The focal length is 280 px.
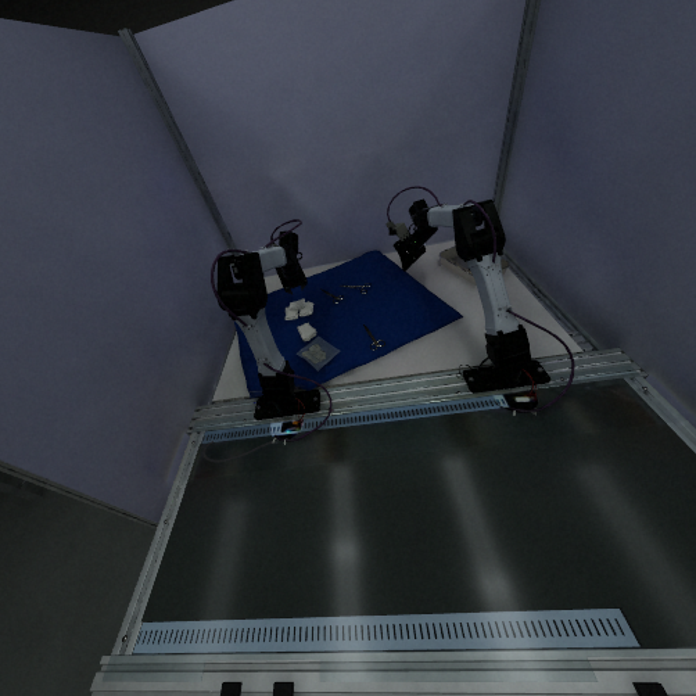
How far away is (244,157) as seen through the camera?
98.3 cm

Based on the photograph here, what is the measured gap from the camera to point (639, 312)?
0.724 meters

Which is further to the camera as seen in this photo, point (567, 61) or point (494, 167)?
point (494, 167)

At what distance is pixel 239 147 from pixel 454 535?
1340 millimetres

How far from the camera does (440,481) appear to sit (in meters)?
0.667

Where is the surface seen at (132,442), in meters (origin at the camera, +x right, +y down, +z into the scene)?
(-0.517, 0.214, 0.660)

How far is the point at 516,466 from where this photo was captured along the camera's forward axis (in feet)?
2.181

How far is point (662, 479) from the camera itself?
61.6cm

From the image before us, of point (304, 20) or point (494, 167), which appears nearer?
point (304, 20)

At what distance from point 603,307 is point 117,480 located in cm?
130.0

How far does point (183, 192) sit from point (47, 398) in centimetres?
81.8

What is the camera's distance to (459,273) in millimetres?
1102

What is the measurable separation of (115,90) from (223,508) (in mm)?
1166

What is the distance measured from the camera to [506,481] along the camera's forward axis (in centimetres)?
65.0

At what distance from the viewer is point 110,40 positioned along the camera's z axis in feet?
2.141

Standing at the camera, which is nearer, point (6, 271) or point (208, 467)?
point (6, 271)

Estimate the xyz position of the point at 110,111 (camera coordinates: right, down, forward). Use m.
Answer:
(-0.653, -0.653, 0.642)

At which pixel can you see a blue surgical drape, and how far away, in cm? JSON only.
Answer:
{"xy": [404, 298], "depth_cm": 108.2}
